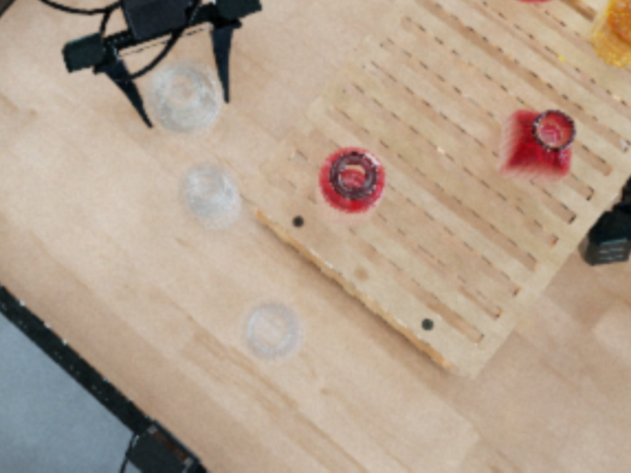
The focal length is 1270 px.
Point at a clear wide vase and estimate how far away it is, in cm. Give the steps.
Location: (179, 108)
Opposite edges: (156, 126), (211, 70)
Apparent size = √((211 − 156)² + (126 − 70)²) = 78 px
Real size ≈ 7.1 cm
Depth = focal length × real size / apparent size = 1270 × 7.1 / 78 = 115.6 cm
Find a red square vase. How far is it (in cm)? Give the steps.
Location: (535, 148)
Opposite edges: (501, 141), (573, 149)
Apparent size = √((573 − 501)² + (149 − 141)²) = 72 px
Real size ≈ 6.0 cm
Depth = focal length × real size / apparent size = 1270 × 6.0 / 72 = 105.8 cm
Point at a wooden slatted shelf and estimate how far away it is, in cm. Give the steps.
Location: (434, 339)
Opposite edges: (380, 18), (609, 202)
Apparent size = √((609 − 380)² + (202 − 18)²) = 294 px
Real size ≈ 24.9 cm
Depth = focal length × real size / apparent size = 1270 × 24.9 / 294 = 107.6 cm
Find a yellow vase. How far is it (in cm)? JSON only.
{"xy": [618, 40], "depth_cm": 103.4}
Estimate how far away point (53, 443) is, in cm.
198.3
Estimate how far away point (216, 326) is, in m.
1.26
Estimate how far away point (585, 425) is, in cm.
119.5
